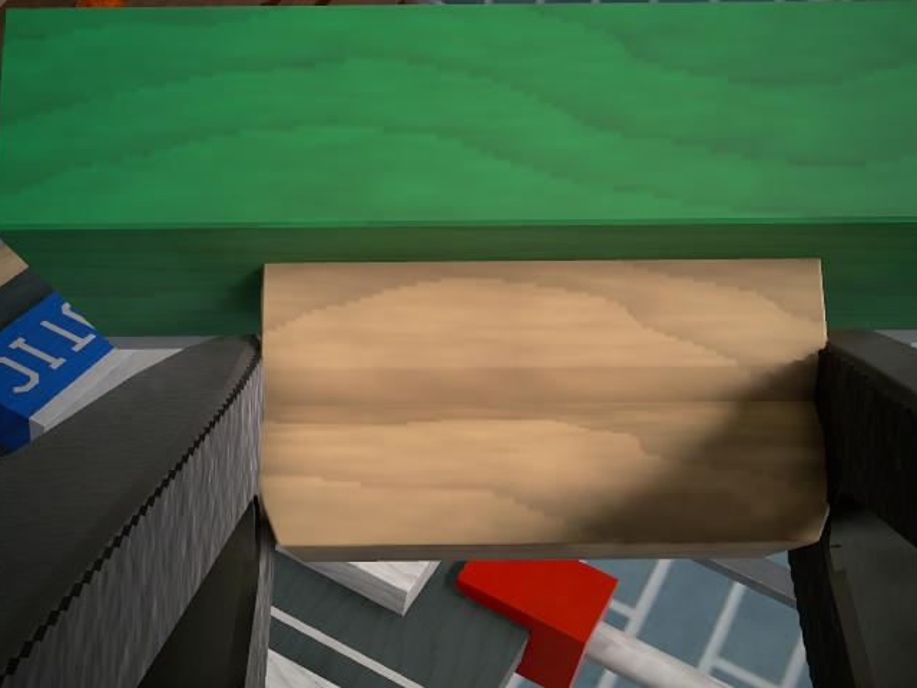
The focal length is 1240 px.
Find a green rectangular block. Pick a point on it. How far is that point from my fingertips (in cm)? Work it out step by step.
Where the fingertips would meet: pixel (528, 415), depth ≈ 9.6 cm
Green rectangular block: pixel (760, 185), depth ≈ 8.2 cm
Forward = object depth − fingertip depth = 8.2 − 9.6 = -1.4 cm
Right of the fingertips ≈ 1.4 cm
Down from the fingertips ≈ -1.6 cm
Total distance = √(forward² + right² + down²) = √((-1.4)² + 1.4² + (-1.6)²) = 2.5 cm
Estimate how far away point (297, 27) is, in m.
0.09
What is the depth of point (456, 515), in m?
0.09
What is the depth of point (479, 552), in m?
0.09
